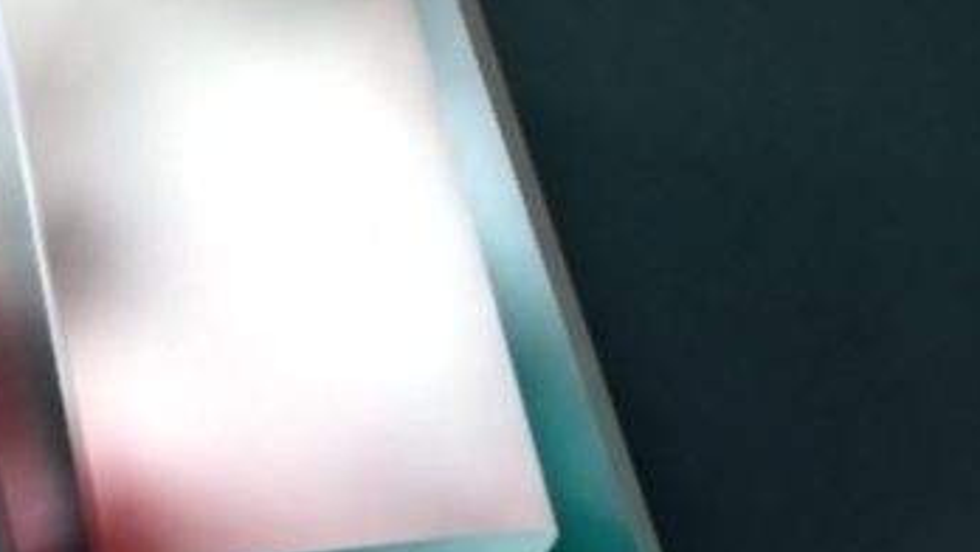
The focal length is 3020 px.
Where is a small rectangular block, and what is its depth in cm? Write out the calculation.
Location: (176, 29)
Edge pixels: (17, 142), (430, 68)
Apparent size = √((430 − 17)² + (142 − 68)²) = 420 px
Actual size ≈ 4.1 cm
Depth = focal length × actual size / apparent size = 3020 × 4.1 / 420 = 29.5 cm
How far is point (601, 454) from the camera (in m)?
0.287
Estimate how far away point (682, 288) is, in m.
0.343
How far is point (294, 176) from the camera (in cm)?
27.8
